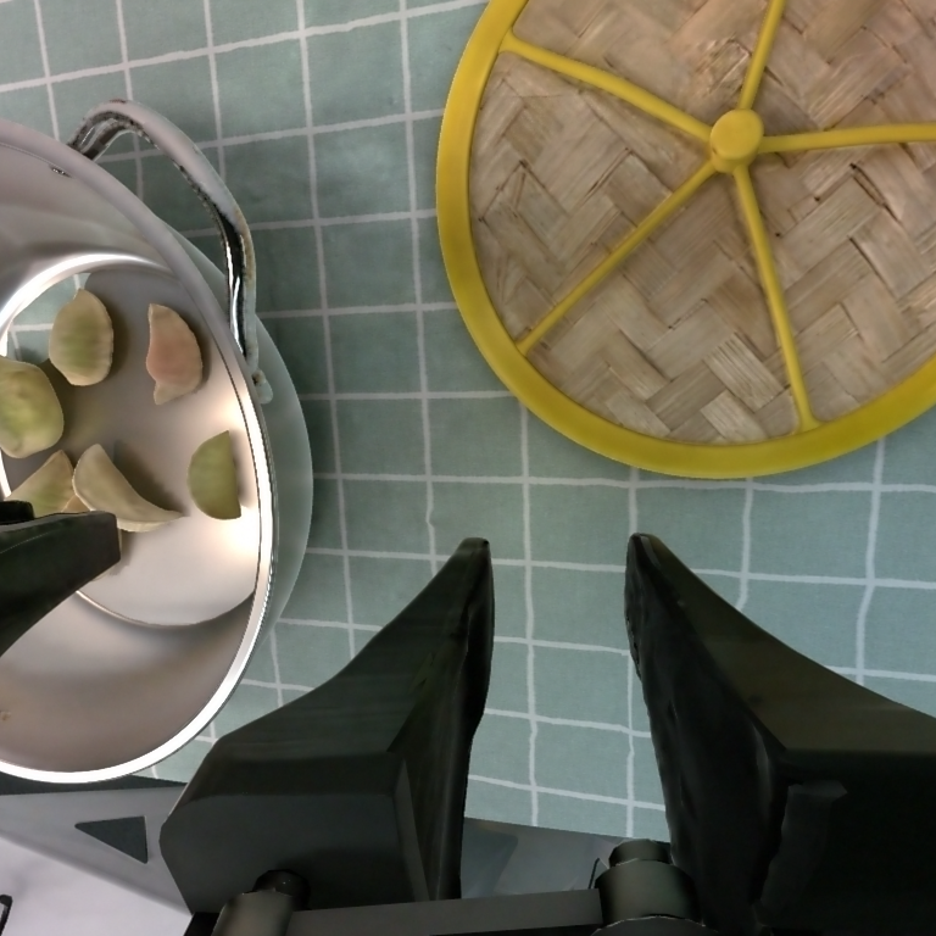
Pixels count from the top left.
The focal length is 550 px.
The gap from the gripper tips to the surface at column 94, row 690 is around 31.0 cm.
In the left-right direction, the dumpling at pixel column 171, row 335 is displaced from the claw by 18.4 cm to the left.
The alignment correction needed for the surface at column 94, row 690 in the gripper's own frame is 24.2 cm to the left and 16.0 cm down.
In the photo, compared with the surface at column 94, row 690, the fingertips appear higher.
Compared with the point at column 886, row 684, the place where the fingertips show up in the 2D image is higher.
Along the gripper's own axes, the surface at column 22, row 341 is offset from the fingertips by 29.0 cm to the left, 0.9 cm up and 19.3 cm forward.
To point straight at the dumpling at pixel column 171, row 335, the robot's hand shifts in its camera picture up.
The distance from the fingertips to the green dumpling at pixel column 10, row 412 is 32.2 cm.
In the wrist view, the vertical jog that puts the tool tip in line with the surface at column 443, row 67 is 12.7 cm up.
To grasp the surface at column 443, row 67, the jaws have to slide left.
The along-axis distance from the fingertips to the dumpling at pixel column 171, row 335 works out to 16.1 cm.
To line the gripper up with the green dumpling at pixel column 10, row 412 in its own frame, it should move 27.8 cm to the left and 2.1 cm down.
